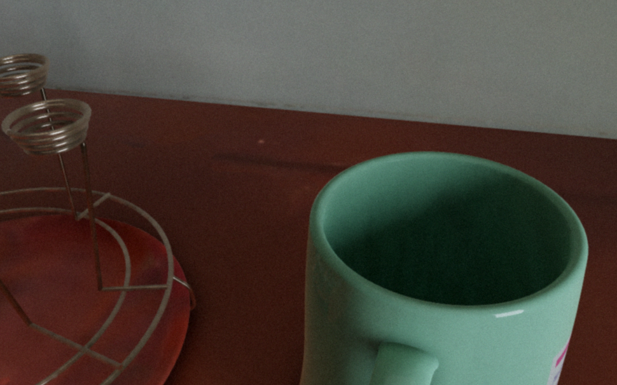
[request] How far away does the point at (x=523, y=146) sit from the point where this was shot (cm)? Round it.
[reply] 41
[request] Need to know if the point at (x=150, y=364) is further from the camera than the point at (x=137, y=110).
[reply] no
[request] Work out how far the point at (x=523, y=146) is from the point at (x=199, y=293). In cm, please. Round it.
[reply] 26
